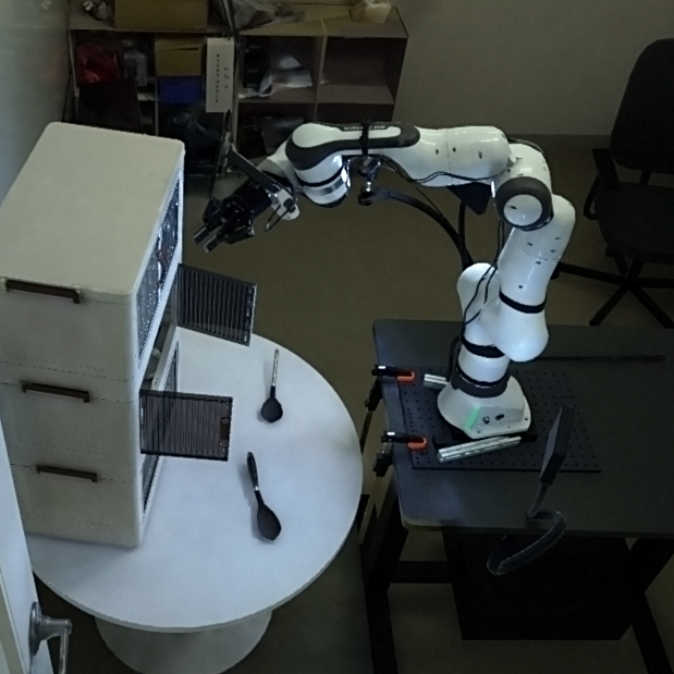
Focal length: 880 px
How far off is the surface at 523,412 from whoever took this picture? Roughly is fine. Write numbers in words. Two hundred fifteen centimetres
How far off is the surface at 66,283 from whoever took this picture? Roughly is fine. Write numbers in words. One hundred forty-six centimetres
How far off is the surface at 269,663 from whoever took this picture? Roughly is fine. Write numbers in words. Two hundred sixty-seven centimetres
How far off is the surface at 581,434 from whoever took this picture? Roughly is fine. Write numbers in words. Two hundred twenty-three centimetres
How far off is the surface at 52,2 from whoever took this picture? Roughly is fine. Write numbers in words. Three hundred ten centimetres
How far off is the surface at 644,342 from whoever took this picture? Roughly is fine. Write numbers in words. Two hundred fifty centimetres
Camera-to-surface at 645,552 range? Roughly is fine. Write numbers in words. Two hundred eighty centimetres
